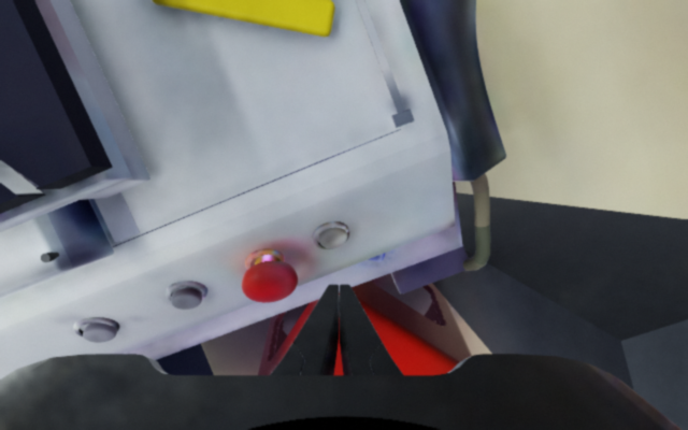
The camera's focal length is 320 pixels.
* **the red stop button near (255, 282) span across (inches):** 1.0
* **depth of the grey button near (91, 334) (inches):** 6.7
